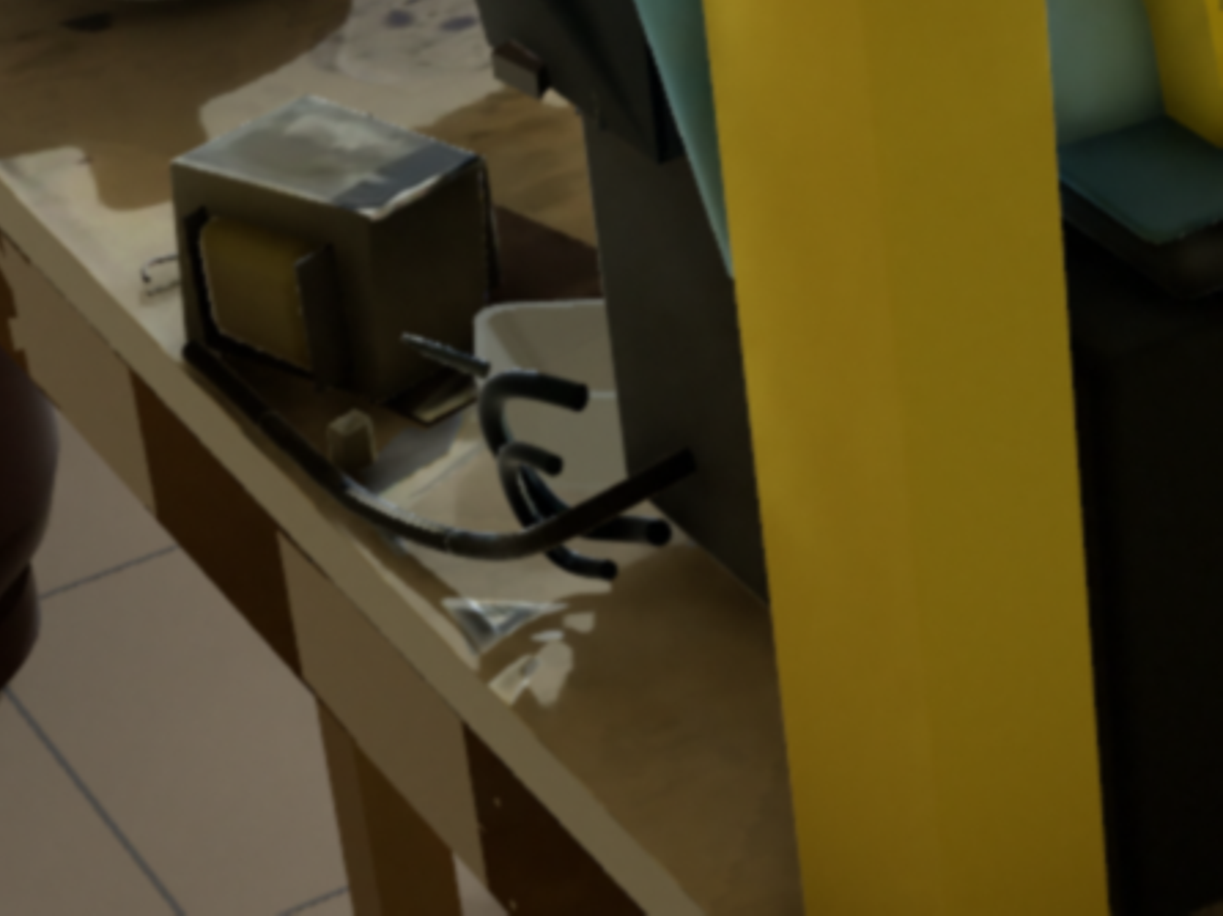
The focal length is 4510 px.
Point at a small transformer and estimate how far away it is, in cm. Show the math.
Location: (316, 220)
Edge pixels: (280, 372), (376, 118)
Apparent span = √((376 − 280)² + (372 − 118)²) = 272 px
True span ≈ 6.5 cm
Depth = focal length × true span / apparent span = 4510 × 6.5 / 272 = 107.8 cm
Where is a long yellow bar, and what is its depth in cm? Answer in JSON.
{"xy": [944, 196], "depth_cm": 73.8}
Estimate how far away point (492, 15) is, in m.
0.889
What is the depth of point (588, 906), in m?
0.995
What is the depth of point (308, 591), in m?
1.053
